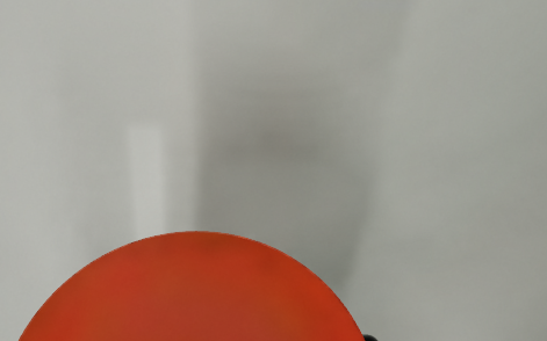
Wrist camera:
Tell me how far into the scene the spot at (28, 336) sits, measured from the camera. Report lengths in centimetres.
Answer: about 7.7 cm
Estimate depth: the spot at (473, 176). Report lengths in centimetres.
Answer: about 16.9 cm
Check: the spot at (535, 277) nearer than 10 cm to camera? Return a boolean.
Answer: false
